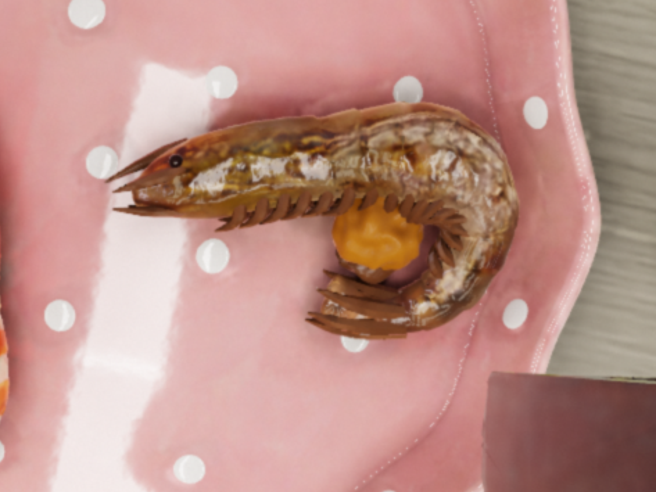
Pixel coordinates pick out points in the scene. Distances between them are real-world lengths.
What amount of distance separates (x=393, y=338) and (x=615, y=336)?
53 millimetres

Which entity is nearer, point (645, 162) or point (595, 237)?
point (595, 237)

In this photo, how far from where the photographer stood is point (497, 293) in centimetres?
24.6

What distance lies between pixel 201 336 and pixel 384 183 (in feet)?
0.17

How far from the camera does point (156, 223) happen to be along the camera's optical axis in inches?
9.46

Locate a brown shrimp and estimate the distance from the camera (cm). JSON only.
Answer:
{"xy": [389, 189], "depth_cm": 22.9}

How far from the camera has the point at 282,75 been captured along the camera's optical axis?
24.1 cm

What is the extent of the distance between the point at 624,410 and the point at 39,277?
19.1 cm

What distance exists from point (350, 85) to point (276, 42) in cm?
1.7

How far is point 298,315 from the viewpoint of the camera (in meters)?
0.24

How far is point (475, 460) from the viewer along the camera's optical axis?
238 mm

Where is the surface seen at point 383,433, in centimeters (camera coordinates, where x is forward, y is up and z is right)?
(24.8, -3.9, 1.2)

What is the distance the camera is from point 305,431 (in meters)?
0.25

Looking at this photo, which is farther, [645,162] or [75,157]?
[645,162]

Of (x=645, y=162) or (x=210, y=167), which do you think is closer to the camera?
(x=210, y=167)

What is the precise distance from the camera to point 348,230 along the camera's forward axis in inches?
9.15

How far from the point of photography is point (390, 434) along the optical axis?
9.79 inches

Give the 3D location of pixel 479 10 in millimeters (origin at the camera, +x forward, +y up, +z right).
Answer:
(243, 48, 31)
